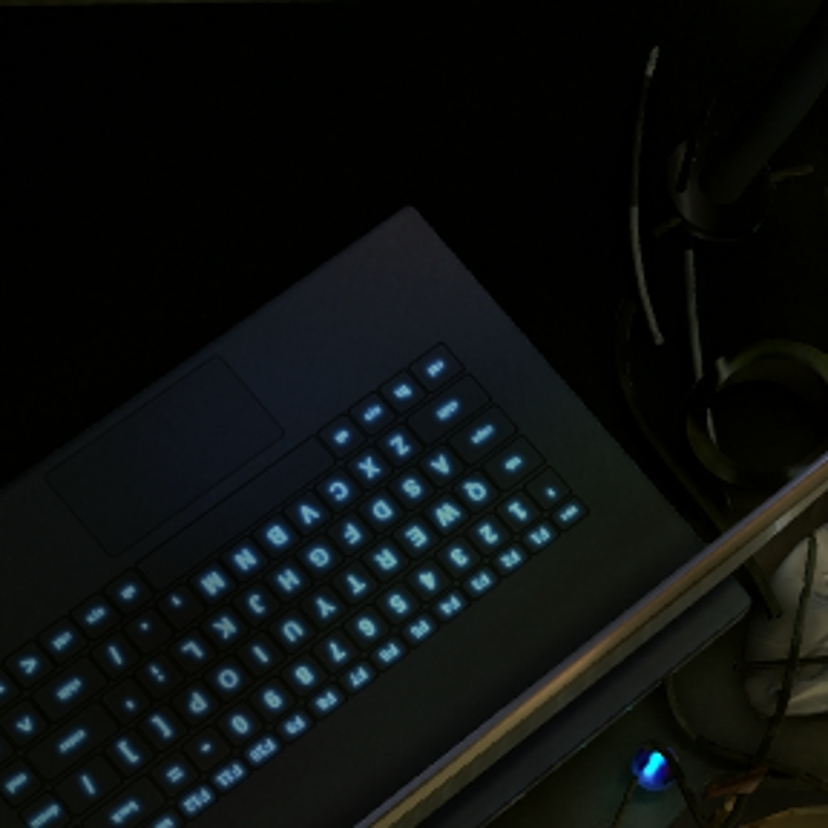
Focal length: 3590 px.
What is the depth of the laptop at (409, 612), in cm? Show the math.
Actual size ≈ 31.3 cm
Endpoints: (218, 338), (532, 787)
Size in the image = √((532 − 218)² + (787 − 338)²) = 548 px
Distance = focal length × actual size / size in the image = 3590 × 31.3 / 548 = 205.0 cm
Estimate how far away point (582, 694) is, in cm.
201.8
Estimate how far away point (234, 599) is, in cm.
198.9
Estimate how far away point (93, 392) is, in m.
2.047
